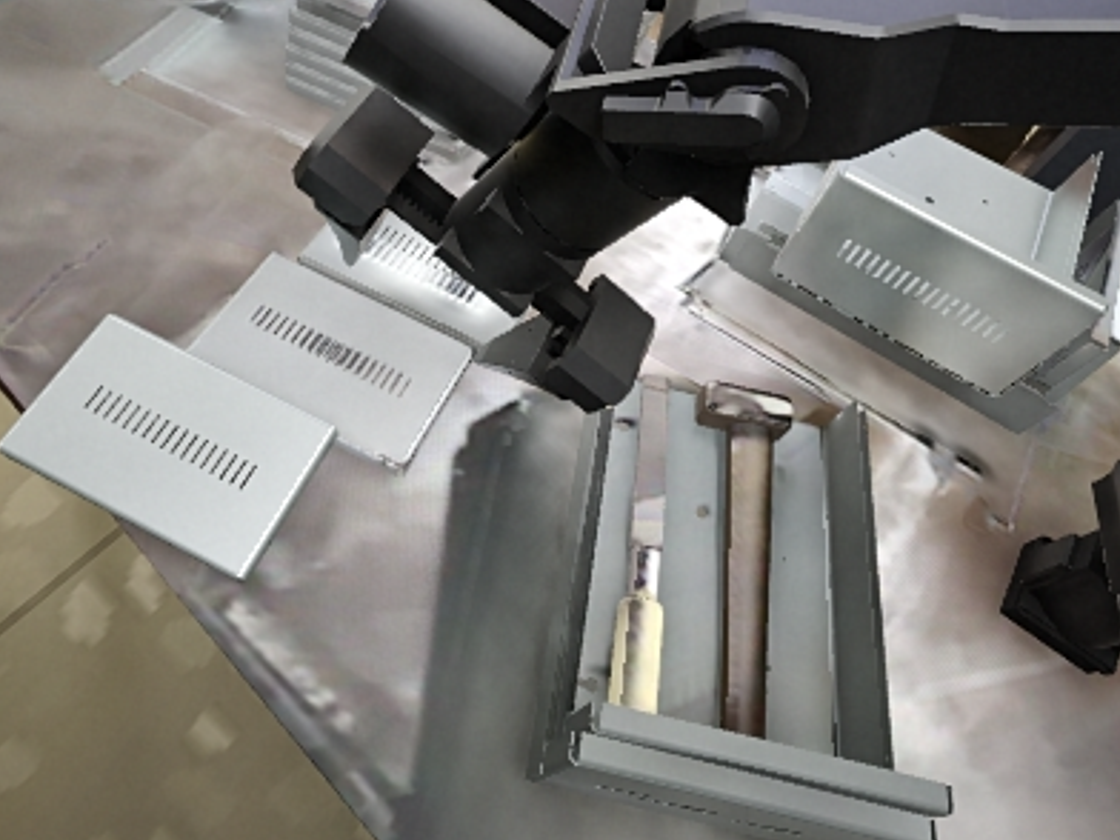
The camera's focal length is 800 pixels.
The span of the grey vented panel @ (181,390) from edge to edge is 105 millimeters.
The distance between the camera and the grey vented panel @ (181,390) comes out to 505 millimeters.
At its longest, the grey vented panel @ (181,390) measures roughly 174 millimeters.
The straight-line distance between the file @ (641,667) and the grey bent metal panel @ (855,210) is 311 millimeters.
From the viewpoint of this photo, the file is 449 millimeters away.
